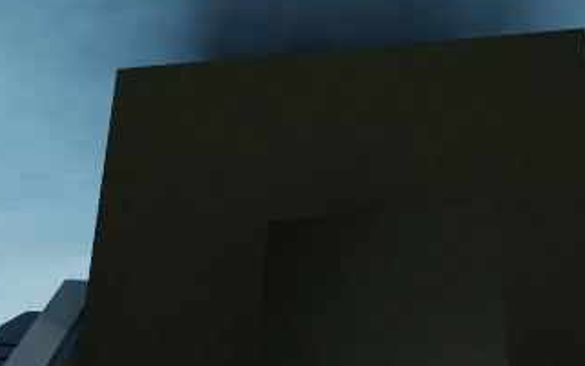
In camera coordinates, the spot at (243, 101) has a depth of 140 mm.
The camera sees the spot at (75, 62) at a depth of 170 mm.
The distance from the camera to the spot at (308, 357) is 128 mm.
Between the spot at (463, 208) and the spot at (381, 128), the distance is 15 mm.
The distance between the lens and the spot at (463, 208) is 134 mm.
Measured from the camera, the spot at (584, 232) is 130 mm away.
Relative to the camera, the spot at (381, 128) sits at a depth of 138 mm.
